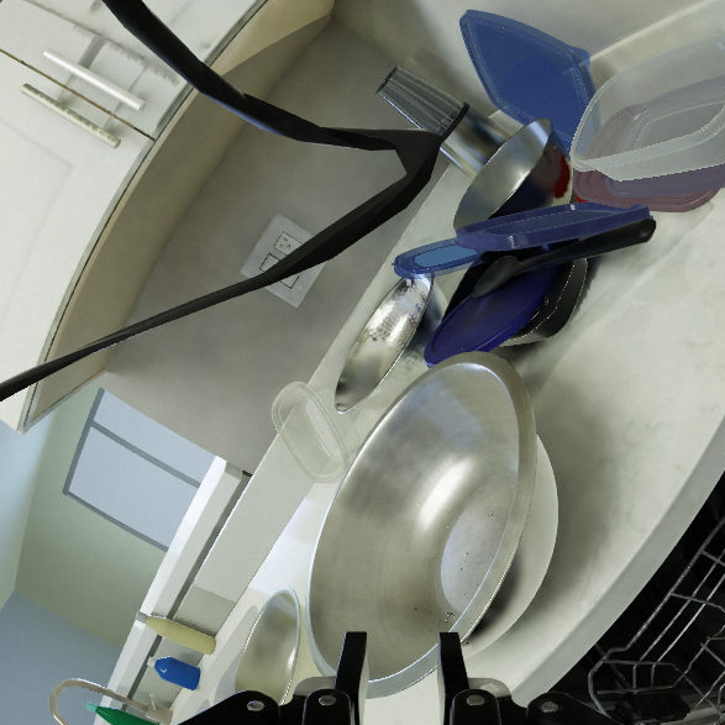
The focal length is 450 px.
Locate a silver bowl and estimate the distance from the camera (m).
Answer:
[440, 462], 0.440 m

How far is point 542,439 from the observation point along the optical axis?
0.37 meters

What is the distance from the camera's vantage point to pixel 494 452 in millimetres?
396

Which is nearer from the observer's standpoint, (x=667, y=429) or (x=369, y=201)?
(x=369, y=201)

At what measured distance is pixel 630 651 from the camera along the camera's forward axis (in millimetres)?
542

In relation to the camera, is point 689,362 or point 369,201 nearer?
point 369,201

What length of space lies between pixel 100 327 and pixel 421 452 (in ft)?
1.73

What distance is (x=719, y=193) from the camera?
28.3 centimetres

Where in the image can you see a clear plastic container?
(316, 425)

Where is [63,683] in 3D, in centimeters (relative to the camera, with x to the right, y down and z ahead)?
(-82.2, 85.8, 81.2)

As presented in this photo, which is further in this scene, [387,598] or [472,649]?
[387,598]

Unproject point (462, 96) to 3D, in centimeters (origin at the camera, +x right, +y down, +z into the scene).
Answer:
(17.5, -48.8, 71.4)

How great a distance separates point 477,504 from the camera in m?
0.40

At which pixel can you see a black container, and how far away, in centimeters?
(546, 313), 38.4 centimeters

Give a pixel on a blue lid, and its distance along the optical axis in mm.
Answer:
(550, 220), 413 mm

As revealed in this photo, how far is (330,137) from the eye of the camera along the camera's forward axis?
0.09m

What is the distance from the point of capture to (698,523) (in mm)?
787

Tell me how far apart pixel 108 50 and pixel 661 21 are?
595mm

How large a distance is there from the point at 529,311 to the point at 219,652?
38.40 inches

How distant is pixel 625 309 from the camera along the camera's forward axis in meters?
0.34

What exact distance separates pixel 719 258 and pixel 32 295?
26.79 inches
